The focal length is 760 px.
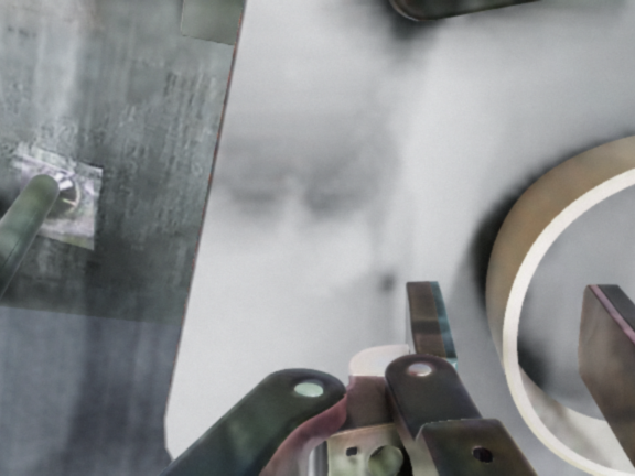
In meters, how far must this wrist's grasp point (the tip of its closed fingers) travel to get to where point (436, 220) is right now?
0.03

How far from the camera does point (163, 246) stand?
3.467ft

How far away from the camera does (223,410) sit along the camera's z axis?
191 millimetres

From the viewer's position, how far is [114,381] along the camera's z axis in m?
1.11

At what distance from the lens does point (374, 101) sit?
6.73 inches

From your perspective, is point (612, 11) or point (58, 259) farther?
point (58, 259)

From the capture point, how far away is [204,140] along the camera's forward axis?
101.7cm

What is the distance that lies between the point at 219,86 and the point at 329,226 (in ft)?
2.79

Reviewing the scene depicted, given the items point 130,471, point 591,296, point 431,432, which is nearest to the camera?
point 431,432

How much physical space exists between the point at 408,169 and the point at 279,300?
4.4cm

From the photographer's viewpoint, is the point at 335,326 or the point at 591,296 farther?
the point at 335,326

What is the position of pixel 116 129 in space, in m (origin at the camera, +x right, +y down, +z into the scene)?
(-0.261, -0.141, 0.994)

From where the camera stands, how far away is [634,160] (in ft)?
0.52

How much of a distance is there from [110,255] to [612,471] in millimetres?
939

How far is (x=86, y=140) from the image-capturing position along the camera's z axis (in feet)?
3.26

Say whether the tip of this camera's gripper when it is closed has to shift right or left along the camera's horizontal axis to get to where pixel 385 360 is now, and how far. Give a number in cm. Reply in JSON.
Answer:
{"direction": "left", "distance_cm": 3.0}

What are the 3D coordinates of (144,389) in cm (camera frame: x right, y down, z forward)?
(-25.3, 22.3, 112.6)

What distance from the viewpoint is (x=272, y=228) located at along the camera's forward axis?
0.18 metres

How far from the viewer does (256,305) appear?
0.601 ft

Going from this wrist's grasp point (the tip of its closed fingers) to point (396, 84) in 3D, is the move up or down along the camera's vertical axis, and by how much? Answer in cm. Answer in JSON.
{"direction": "up", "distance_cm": 5.3}

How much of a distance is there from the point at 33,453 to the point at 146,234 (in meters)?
0.38

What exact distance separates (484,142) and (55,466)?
3.670ft

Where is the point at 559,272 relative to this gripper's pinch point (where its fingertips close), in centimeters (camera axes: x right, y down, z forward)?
(1.9, -1.0, 2.3)

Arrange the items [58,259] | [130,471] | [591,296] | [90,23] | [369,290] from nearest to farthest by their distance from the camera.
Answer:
1. [591,296]
2. [369,290]
3. [90,23]
4. [58,259]
5. [130,471]

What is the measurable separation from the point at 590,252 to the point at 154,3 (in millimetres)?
857

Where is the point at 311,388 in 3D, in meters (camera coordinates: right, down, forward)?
(-0.001, 0.023, 0.119)

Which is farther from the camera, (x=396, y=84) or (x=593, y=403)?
(x=593, y=403)
